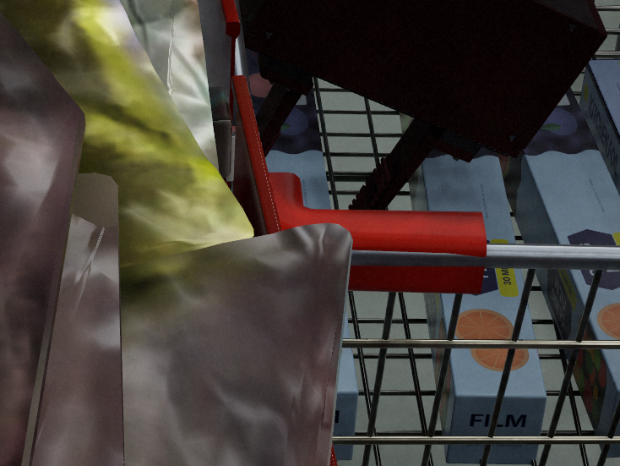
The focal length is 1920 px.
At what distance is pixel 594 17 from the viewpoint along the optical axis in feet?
3.108

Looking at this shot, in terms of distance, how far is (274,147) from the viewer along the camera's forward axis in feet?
3.385

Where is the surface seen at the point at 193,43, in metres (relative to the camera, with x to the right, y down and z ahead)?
(-0.035, -0.056, 0.567)

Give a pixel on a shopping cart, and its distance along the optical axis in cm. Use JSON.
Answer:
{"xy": [411, 252], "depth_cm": 64.7}

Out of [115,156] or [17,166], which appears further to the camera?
[115,156]

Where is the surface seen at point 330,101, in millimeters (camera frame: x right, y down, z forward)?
(20, -126, 1849)

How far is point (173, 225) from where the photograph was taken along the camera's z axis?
0.453 meters

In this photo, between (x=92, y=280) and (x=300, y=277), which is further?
(x=300, y=277)

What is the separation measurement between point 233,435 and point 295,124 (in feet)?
2.138

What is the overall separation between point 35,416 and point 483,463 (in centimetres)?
46.9

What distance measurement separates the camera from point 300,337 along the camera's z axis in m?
0.430

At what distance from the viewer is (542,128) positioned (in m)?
1.061

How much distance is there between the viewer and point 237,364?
1.380ft

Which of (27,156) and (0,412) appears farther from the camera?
(27,156)

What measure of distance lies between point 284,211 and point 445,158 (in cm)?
38.8

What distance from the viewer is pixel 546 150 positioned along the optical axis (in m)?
1.043

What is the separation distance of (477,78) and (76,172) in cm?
60.3

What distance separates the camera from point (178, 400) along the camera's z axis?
0.412 meters
